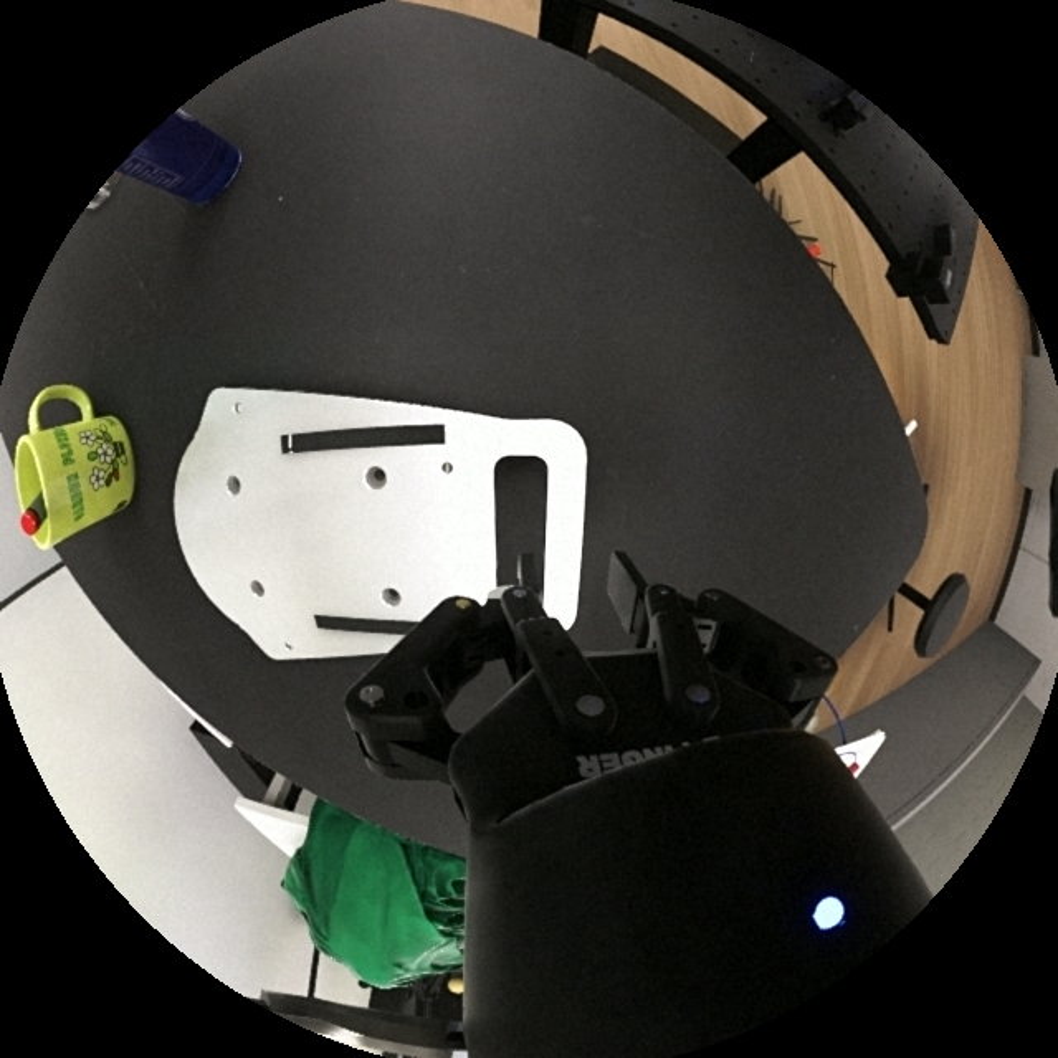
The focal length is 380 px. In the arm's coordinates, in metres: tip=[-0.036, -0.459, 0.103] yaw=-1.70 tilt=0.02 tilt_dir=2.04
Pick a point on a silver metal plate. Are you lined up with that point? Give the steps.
Silver metal plate: pixel (295, 501)
Going straight down, the gripper lands at: (563, 546)
Gap right in the image ≈ -0.151 m
Gap up in the image ≈ 0.023 m
Image right, in the arm's axes = (cos(yaw), sin(yaw)) = (cos(-1.70), sin(-1.70)) = (-0.129, -0.992)
Image up, in the arm's axes = (-sin(yaw), cos(yaw)) = (0.992, -0.129)
Move = gap right × image right + gap up × image up = -0.151 × (-0.129, -0.992) + 0.023 × (0.992, -0.129) = (0.042, 0.147) m
New position = tip + move = (-0.036, -0.459) + (0.042, 0.147) = (0.006, -0.312) m
Distance to move = √(0.042² + 0.147²) = 0.153 m
Lined up (within 0.02 m)? 0.153 ≥ 0.02, so no
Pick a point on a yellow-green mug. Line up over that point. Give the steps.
Yellow-green mug: pixel (108, 486)
Going straight down, the gripper lands at: (563, 546)
Gap right in the image ≈ -0.341 m
Gap up in the image ≈ 0.042 m
Image right, in the arm's axes = (cos(yaw), sin(yaw)) = (cos(-1.70), sin(-1.70)) = (-0.129, -0.992)
Image up, in the arm's axes = (-sin(yaw), cos(yaw)) = (0.992, -0.129)
Move = gap right × image right + gap up × image up = -0.341 × (-0.129, -0.992) + 0.042 × (0.992, -0.129) = (0.086, 0.333) m
New position = tip + move = (-0.036, -0.459) + (0.086, 0.333) = (0.050, -0.126) m
Distance to move = √(0.086² + 0.333²) = 0.344 m
Lined up before moving (within 0.02 m)? 0.344 ≥ 0.02, so no
